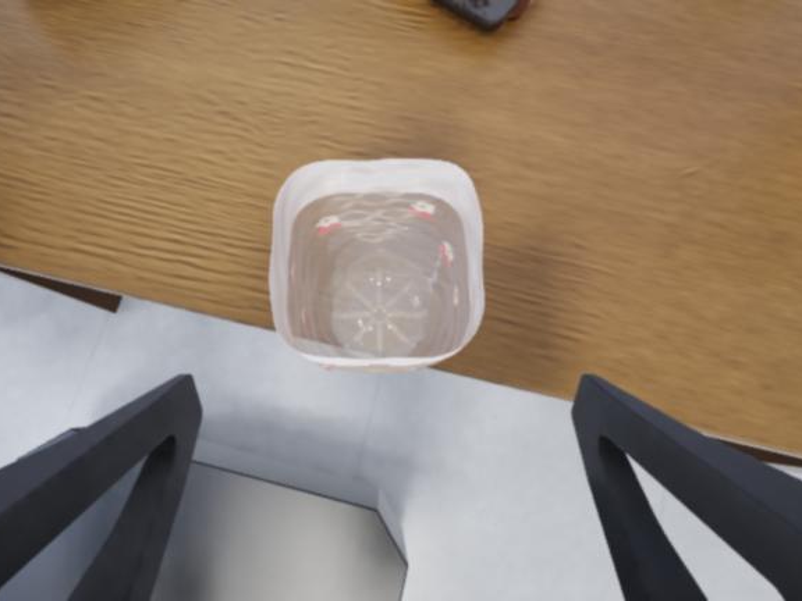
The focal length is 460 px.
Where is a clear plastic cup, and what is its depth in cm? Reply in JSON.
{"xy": [393, 278], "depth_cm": 23.6}
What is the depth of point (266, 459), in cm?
85.9
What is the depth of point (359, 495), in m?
0.743
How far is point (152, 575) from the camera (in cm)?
9.6
